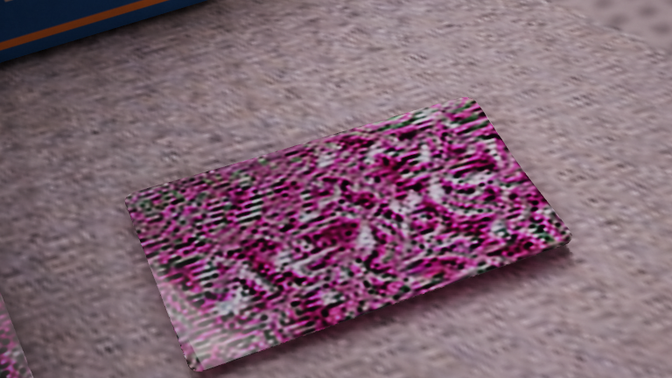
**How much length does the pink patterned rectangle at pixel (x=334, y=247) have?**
87 millimeters

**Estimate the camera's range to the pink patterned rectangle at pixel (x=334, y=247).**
347 millimeters

